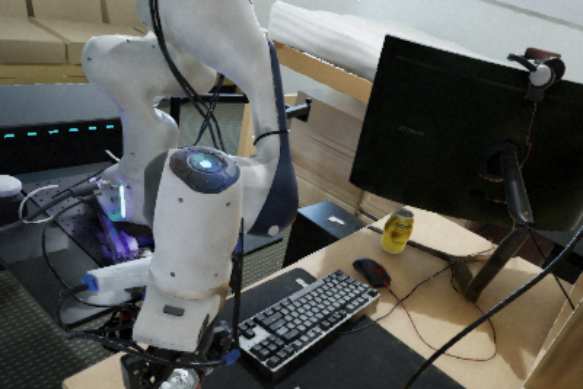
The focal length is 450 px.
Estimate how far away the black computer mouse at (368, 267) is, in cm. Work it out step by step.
Real size: about 10.3 cm
Edges: (358, 257), (386, 285)
Size in pixels = sqrt((386 - 358)^2 + (285 - 257)^2) = 40 px
Distance from the camera = focal length * real size / size in pixels = 450 * 10.3 / 40 = 115.9 cm
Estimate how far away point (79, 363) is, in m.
1.61
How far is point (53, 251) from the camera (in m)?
0.97
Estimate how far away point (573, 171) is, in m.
1.20
